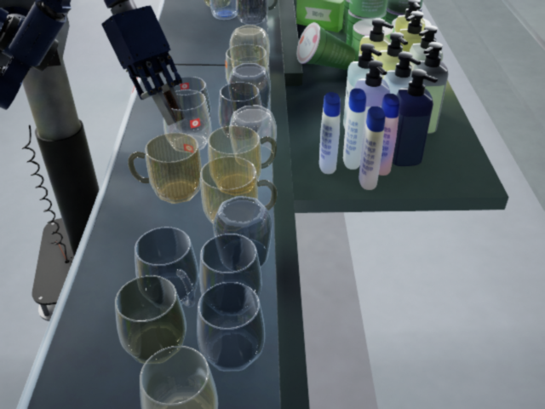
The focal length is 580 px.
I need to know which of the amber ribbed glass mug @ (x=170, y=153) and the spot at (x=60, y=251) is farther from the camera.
the spot at (x=60, y=251)

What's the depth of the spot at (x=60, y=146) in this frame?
1.92 m

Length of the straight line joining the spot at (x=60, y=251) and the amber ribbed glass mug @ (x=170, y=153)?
1.54 m

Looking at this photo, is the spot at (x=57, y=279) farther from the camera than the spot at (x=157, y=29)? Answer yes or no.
yes

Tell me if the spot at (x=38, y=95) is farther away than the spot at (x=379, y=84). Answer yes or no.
yes

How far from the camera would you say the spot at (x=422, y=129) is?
1.06 m

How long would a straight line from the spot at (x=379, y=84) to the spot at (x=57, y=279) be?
1.65 m

